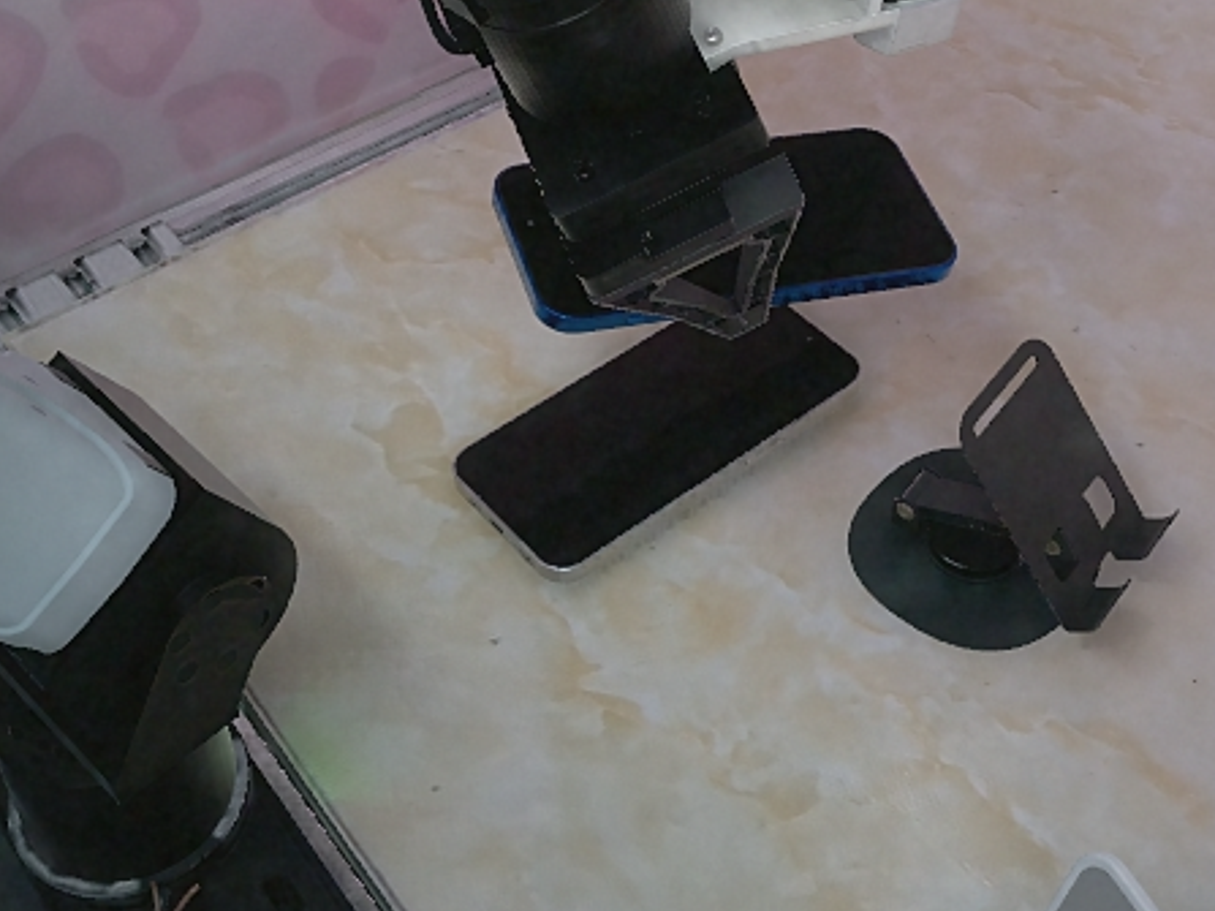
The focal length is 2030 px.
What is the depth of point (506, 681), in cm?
67.0
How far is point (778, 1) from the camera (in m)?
0.60
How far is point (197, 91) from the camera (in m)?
0.91
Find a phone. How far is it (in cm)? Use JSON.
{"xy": [705, 411], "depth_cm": 74.4}
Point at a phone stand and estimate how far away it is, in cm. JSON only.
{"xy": [979, 537], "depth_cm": 70.4}
